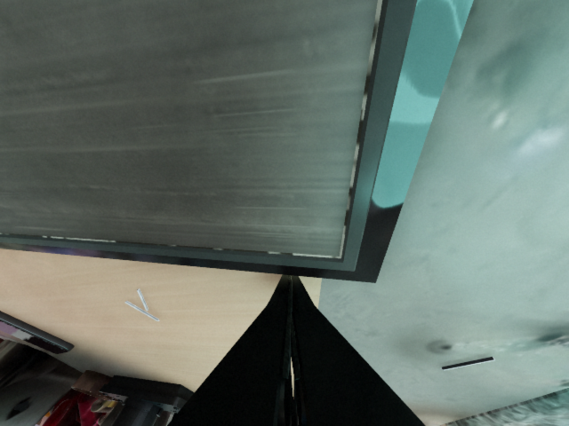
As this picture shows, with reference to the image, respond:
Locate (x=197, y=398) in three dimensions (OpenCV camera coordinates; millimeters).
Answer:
(-16, 34, 31)

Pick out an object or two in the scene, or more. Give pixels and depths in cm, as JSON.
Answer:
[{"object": "phone", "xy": [44, 343], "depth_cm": 25.0}]

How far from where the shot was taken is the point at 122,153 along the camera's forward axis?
6.0cm

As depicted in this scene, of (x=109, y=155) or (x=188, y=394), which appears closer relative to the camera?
(x=109, y=155)

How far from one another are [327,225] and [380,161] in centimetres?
2.7

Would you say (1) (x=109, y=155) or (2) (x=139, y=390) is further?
(2) (x=139, y=390)

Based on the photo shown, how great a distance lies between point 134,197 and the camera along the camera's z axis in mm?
70

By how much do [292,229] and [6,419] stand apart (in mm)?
655

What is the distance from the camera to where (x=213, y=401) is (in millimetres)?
30

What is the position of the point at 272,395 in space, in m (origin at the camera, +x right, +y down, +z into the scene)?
(-0.002, 0.033, 0.031)

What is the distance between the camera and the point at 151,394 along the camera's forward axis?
292mm

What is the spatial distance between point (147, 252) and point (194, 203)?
4.5 centimetres

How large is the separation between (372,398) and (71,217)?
0.447 ft

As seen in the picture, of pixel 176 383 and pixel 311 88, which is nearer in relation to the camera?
pixel 311 88

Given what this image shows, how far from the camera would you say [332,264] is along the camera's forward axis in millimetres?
70

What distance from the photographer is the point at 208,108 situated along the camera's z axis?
1.89 inches

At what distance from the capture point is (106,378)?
0.355m

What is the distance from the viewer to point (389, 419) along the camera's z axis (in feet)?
0.088
